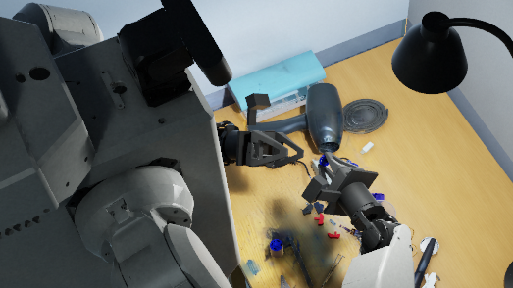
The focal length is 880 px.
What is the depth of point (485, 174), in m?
1.932
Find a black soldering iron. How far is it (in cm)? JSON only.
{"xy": [427, 253], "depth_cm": 180.5}
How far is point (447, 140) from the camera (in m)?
1.973
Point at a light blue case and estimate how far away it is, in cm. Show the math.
Location: (303, 64)
Edges: (233, 97), (319, 62)
Size in the image = sqrt((319 - 233)^2 + (97 - 62)^2) = 93 px
Actual size ≈ 21.3 cm
Depth = focal length * actual size / size in the image = 880 * 21.3 / 93 = 201.5 cm
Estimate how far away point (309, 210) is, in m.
1.860
